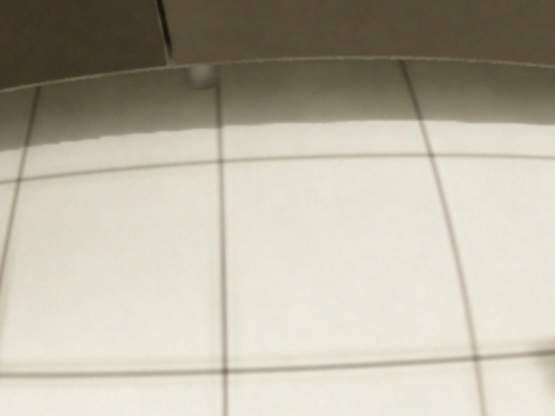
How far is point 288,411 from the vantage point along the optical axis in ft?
1.307

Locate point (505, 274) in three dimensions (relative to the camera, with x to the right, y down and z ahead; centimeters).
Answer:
(20.2, 5.2, 46.6)

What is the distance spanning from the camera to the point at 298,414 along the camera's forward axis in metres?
0.397

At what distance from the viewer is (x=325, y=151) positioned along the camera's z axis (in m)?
0.534

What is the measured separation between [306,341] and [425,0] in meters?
0.274

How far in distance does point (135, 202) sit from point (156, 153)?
0.059 metres

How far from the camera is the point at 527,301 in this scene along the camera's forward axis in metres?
0.453

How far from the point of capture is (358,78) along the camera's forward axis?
23.27 inches

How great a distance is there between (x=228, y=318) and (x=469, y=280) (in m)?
0.209

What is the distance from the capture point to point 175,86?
0.583 metres

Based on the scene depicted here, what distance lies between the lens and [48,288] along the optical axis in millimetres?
451

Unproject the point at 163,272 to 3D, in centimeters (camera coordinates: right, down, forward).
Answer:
(-9.6, 5.4, 46.1)

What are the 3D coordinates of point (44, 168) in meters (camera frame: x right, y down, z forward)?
(-0.229, -0.044, 0.524)

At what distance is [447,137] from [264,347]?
28.5 cm

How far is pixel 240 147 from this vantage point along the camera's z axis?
21.08 inches

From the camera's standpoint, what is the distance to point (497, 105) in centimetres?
57.8

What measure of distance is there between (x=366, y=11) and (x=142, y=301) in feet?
0.946
